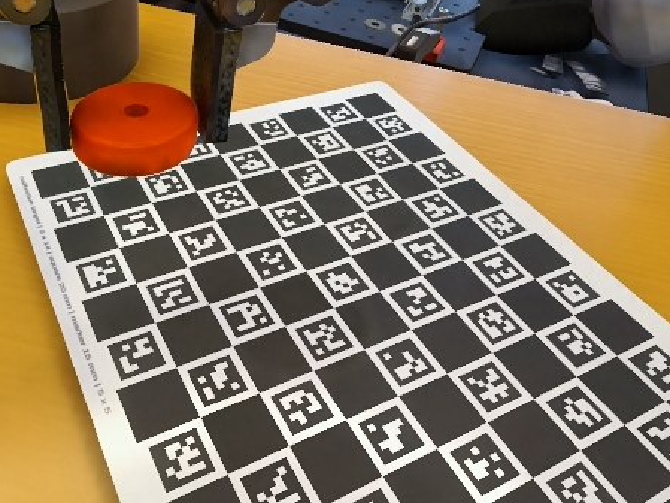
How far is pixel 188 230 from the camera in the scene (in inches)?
9.64

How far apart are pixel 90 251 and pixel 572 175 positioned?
0.26 m

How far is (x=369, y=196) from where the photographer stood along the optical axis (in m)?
0.28

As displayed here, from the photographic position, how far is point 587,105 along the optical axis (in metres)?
0.42

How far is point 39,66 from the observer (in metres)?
0.15

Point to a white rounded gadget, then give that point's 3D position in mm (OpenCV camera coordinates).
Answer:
(646, 12), at (245, -189, 515)

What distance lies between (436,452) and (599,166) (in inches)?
9.31

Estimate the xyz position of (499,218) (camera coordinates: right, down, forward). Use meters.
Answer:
(0.070, -0.014, 0.275)

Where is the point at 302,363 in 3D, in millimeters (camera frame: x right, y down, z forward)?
(-11, 37, 208)

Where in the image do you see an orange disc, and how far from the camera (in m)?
(169, 120), 0.177 m

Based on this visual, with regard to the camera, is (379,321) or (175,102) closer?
(175,102)

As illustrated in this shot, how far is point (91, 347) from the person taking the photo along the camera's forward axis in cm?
20.0

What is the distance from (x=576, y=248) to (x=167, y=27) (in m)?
0.29

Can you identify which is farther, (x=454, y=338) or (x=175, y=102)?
(x=454, y=338)

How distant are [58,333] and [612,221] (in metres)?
0.27

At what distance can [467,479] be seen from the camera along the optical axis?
18.8 cm

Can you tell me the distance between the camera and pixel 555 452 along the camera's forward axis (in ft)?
0.65

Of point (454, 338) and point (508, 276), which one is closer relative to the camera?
point (454, 338)

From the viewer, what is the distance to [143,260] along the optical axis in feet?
0.76
